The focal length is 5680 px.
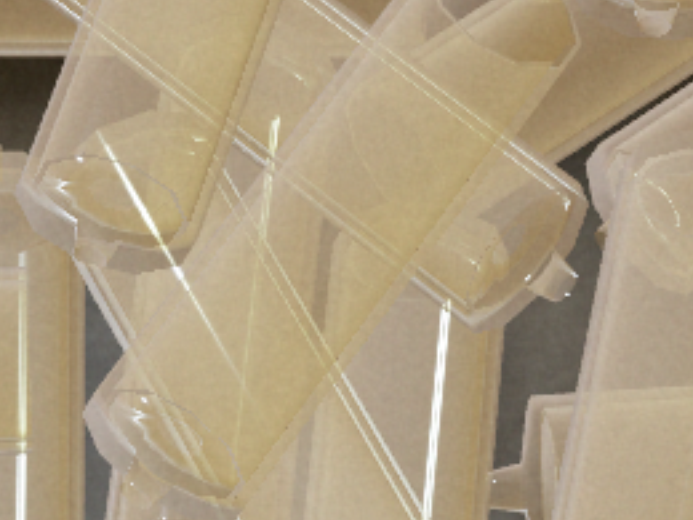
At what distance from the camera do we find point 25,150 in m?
0.478

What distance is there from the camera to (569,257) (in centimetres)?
47.3

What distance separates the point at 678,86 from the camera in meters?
0.483

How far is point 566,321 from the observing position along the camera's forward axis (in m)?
0.469

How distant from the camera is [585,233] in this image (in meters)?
0.475

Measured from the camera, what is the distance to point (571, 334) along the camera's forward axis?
469mm

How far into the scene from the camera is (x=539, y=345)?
1.535 feet

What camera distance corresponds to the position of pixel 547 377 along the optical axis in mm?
466

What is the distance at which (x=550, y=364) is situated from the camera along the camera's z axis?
18.38 inches

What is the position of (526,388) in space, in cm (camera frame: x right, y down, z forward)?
(1.5, 1.0, 46.6)
